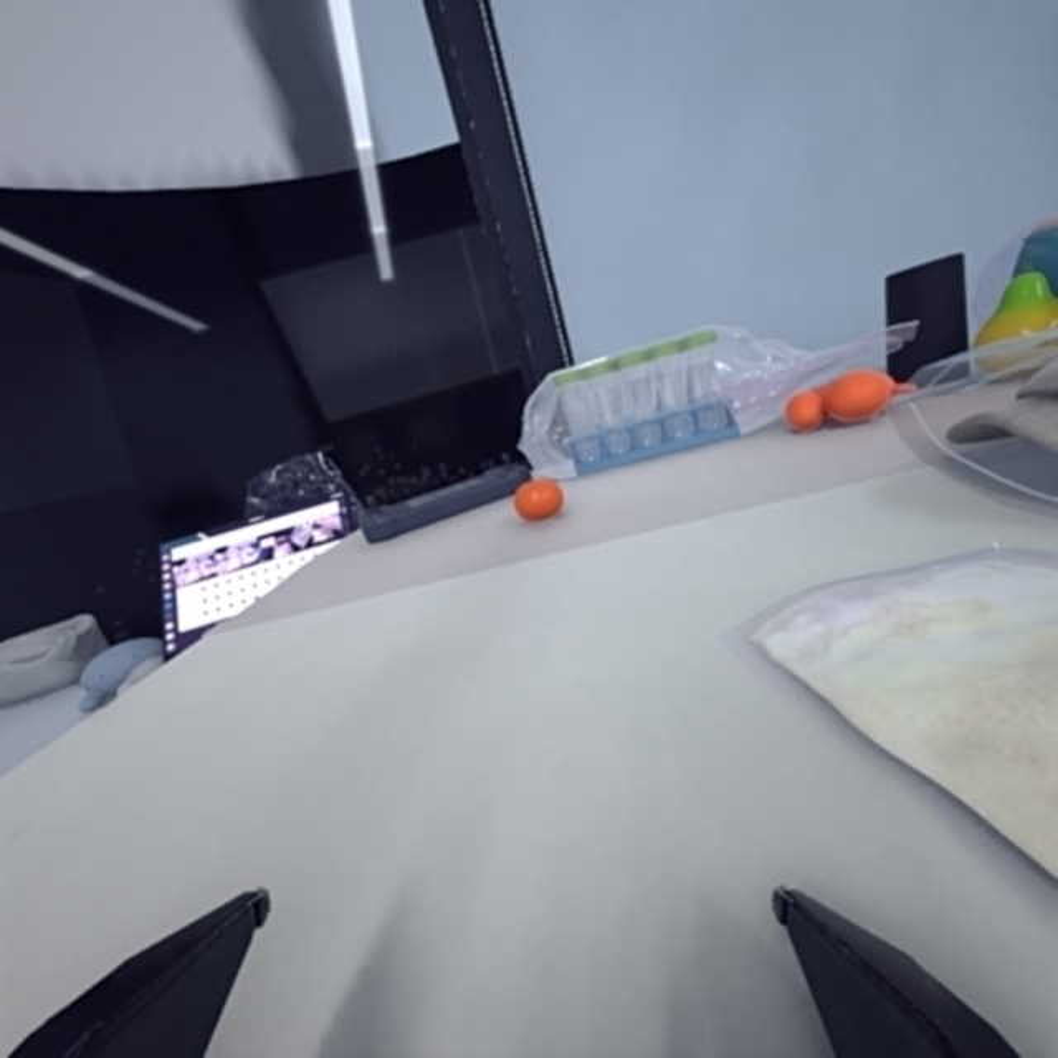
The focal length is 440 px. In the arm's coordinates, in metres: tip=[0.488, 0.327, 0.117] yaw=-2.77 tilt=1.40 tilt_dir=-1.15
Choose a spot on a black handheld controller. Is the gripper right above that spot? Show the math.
Black handheld controller: at (389, 528)
Going straight down, the gripper lands at: (555, 989)
Error right in the picture ≈ -0.158 m
Error up in the picture ≈ 0.410 m
Picture right, in the arm's axes = (cos(yaw), sin(yaw)) = (cos(-2.77), sin(-2.77)) = (-0.932, -0.363)
Picture up, in the arm's axes = (-sin(yaw), cos(yaw)) = (0.363, -0.932)
Move = error right × picture right + error up × picture up = -0.158 × (-0.932, -0.363) + 0.410 × (0.363, -0.932) = (0.296, -0.325) m
New position = tip + move = (0.488, 0.327) + (0.296, -0.325) = (0.784, 0.002) m
Length of the move = √(0.296² + (-0.325)²) = 0.440 m
Lined up (within 0.02 m)? 0.440 ≥ 0.02, so no
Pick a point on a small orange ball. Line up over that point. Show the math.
Small orange ball: at (544, 495)
Going straight down, the gripper lands at: (555, 989)
Error right in the picture ≈ 0.017 m, ignoring height (the point only appears left of the landing spot because of the viewpoint)
Error up in the picture ≈ 0.312 m
Picture right, in the arm's axes = (cos(yaw), sin(yaw)) = (cos(-2.77), sin(-2.77)) = (-0.932, -0.363)
Picture up, in the arm's axes = (-sin(yaw), cos(yaw)) = (0.363, -0.932)
Move = error right × picture right + error up × picture up = 0.017 × (-0.932, -0.363) + 0.312 × (0.363, -0.932) = (0.097, -0.297) m
New position = tip + move = (0.488, 0.327) + (0.097, -0.297) = (0.585, 0.030) m
Length of the move = √(0.097² + (-0.297)²) = 0.312 m
Lined up before the move (within 0.02 m)? 0.312 ≥ 0.02, so no
